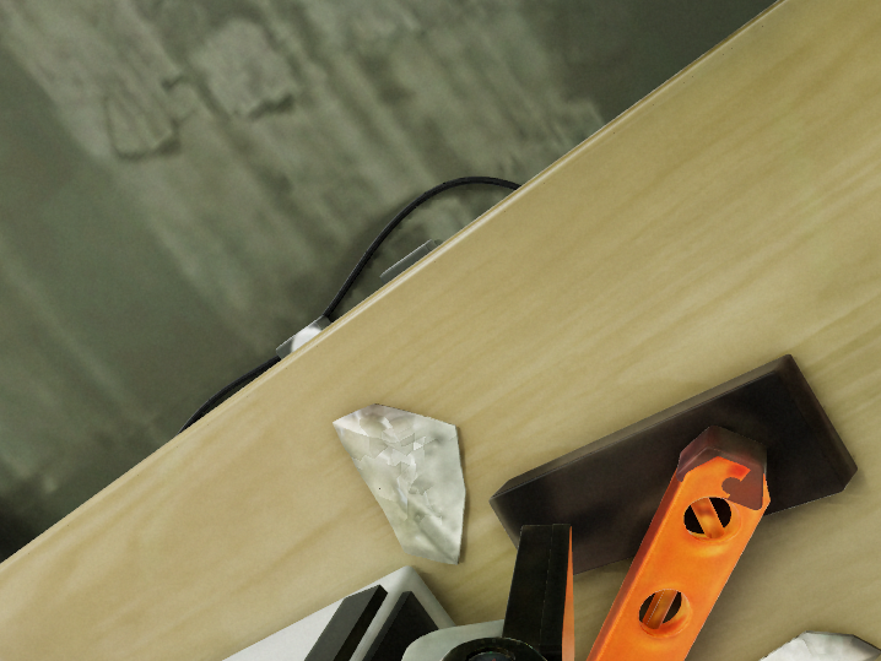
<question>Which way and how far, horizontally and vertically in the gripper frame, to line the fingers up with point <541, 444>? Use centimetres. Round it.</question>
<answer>Aligning the claw with point <541, 444> in the gripper's frame takes 5 centimetres to the left and 10 centimetres down.</answer>
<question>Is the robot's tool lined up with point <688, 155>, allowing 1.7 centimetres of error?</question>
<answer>No.</answer>
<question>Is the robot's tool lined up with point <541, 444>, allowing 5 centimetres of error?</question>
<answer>No.</answer>
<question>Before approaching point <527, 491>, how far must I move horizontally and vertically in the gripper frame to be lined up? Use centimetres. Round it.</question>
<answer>To line the gripper up with point <527, 491> in its own frame, it should move 6 centimetres to the left and 12 centimetres down.</answer>
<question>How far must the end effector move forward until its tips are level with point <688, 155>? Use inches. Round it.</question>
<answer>The along-axis distance from the fingertips to point <688, 155> works out to 12 inches.</answer>
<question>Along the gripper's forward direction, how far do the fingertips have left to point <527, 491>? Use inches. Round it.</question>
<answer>The approach-axis offset between the TCP and point <527, 491> is 13 inches.</answer>
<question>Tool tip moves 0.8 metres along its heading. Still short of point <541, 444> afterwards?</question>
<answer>No.</answer>
